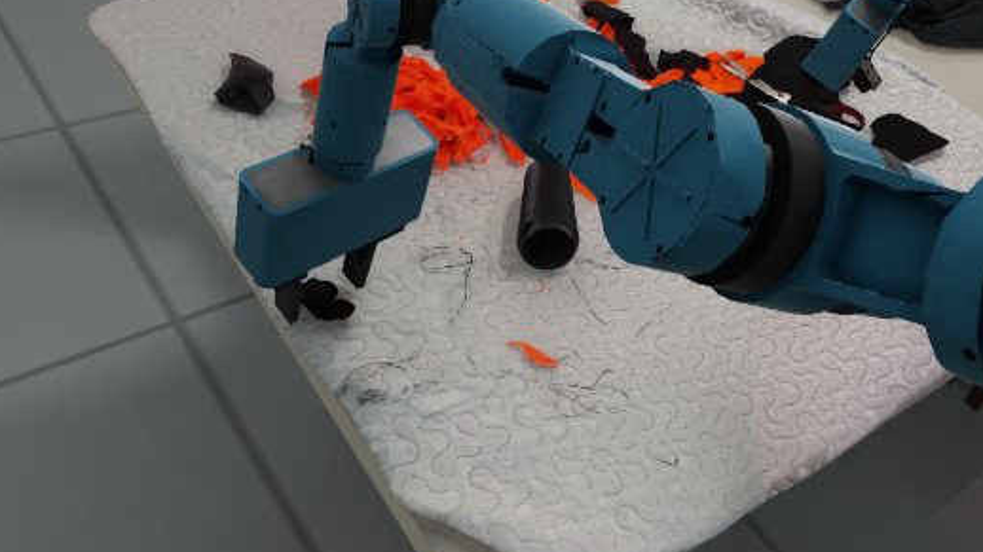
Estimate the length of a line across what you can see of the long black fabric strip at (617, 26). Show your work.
True size ≈ 10.6 cm
Edge pixels: (593, 0), (652, 64)
Apparent size = √((652 - 593)² + (64 - 0)²) = 87 px
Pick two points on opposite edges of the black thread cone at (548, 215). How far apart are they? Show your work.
True size ≈ 5.1 cm
Edge pixels: (519, 215), (576, 215)
Apparent size = 576 - 519 = 57 px
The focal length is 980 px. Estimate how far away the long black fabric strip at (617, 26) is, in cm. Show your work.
Distance = focal length · true size / apparent size = 980 · 10.6 / 87 = 119.4 cm
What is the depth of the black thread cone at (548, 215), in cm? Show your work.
Distance = focal length · true size / apparent size = 980 · 5.1 / 57 = 87.7 cm
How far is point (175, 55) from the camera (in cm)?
103.6
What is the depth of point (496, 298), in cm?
86.0
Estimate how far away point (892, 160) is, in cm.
42.7
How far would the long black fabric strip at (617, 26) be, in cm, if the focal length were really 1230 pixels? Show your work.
Distance = focal length · true size / apparent size = 1230 · 10.6 / 87 = 149.9 cm
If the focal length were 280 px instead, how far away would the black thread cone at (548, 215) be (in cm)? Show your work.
Distance = focal length · true size / apparent size = 280 · 5.1 / 57 = 25.1 cm
